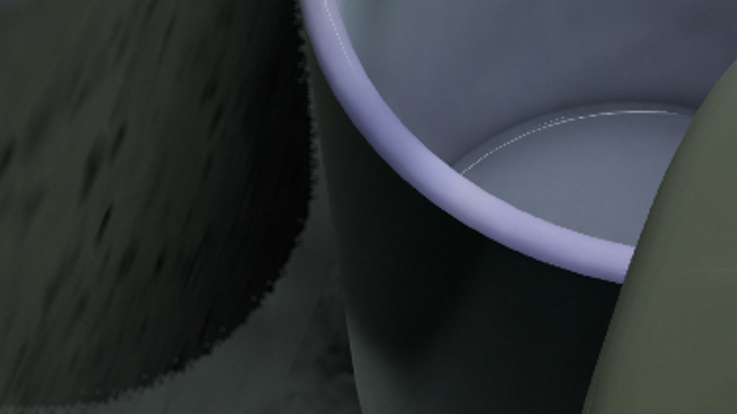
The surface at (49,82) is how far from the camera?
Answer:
195 millimetres
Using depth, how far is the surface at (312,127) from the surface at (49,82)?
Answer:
102 millimetres
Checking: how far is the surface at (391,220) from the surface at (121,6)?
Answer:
41 millimetres
